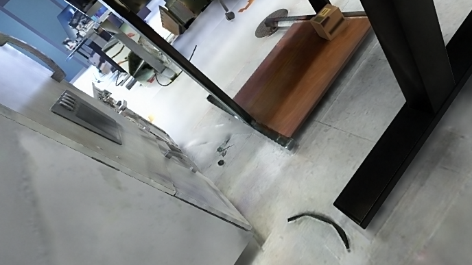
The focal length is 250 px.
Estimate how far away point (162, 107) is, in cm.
163.3
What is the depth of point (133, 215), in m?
0.413
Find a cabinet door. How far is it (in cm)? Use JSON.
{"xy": [27, 90], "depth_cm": 37.5}
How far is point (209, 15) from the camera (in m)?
2.297
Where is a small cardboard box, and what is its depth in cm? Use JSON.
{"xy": [327, 22], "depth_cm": 82.4}
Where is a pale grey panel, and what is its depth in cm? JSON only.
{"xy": [206, 191], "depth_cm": 59.4}
